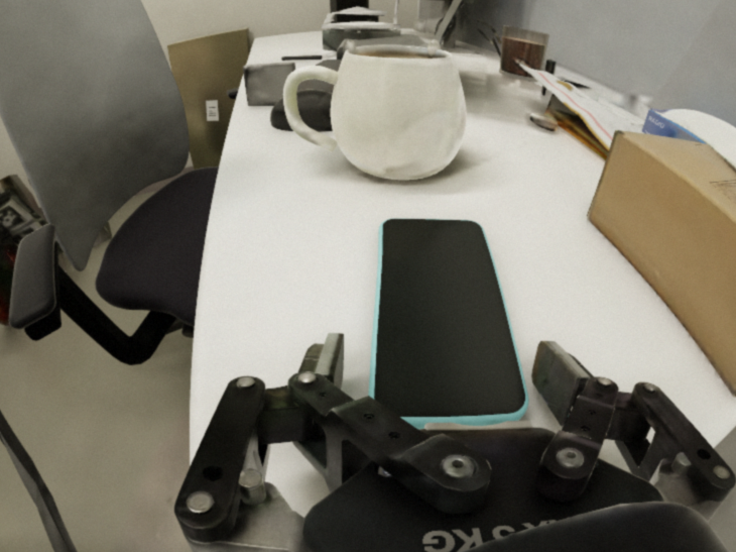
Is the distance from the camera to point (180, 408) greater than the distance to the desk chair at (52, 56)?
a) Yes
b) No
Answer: a)
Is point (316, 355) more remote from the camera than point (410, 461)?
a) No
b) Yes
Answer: b)
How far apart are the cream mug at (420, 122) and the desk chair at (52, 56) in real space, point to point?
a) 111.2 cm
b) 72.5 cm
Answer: b)
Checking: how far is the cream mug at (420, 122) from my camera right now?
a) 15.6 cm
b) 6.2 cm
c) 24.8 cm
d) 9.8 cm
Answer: c)
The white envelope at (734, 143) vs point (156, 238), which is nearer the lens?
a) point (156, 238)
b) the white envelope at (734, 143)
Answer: b)
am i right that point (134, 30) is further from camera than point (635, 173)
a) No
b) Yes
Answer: b)
